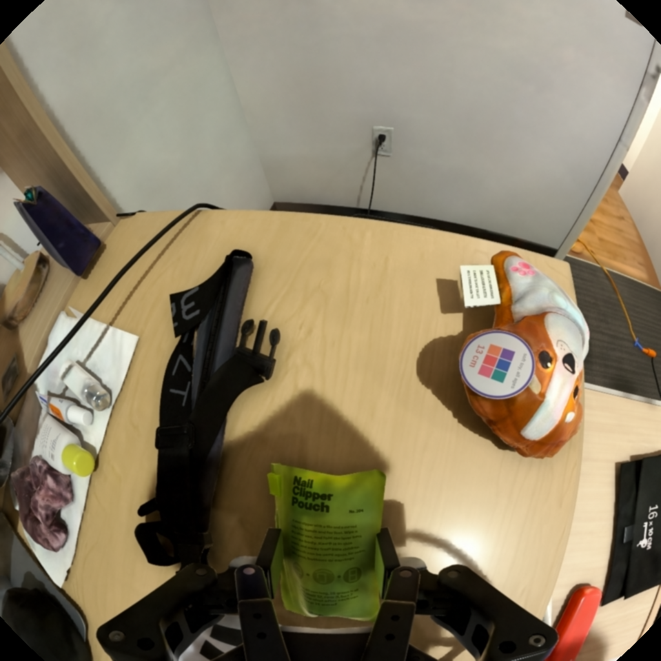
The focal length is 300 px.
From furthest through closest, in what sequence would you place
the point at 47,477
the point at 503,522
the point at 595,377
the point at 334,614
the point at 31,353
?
the point at 595,377 → the point at 31,353 → the point at 47,477 → the point at 503,522 → the point at 334,614

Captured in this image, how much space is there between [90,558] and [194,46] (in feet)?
3.611

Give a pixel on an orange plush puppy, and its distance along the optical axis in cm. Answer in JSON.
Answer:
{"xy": [527, 397], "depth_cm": 12.6}

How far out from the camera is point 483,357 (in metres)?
0.144

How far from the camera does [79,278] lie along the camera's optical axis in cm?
29.8

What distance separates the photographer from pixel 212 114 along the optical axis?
728 mm

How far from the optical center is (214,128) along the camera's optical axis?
0.762 metres

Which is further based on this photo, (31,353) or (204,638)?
(31,353)

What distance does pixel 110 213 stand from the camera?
321mm

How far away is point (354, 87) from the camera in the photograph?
2.338 ft

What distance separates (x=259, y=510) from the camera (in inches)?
6.70

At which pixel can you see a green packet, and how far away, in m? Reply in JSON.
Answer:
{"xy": [321, 507], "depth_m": 0.126}

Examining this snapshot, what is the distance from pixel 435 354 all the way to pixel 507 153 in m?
0.948

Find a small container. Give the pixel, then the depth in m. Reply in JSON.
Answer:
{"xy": [61, 448], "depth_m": 0.173}

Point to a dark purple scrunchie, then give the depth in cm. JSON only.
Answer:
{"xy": [44, 488], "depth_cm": 16.0}

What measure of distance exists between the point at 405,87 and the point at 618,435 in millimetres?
959

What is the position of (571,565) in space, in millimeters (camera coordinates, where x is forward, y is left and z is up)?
(159, -234, -228)

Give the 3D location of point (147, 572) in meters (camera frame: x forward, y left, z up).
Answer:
(0.149, 0.142, -0.188)

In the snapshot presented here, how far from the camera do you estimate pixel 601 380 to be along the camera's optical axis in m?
0.838

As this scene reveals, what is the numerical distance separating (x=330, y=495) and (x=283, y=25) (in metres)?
1.060

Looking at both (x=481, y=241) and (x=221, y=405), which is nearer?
(x=221, y=405)
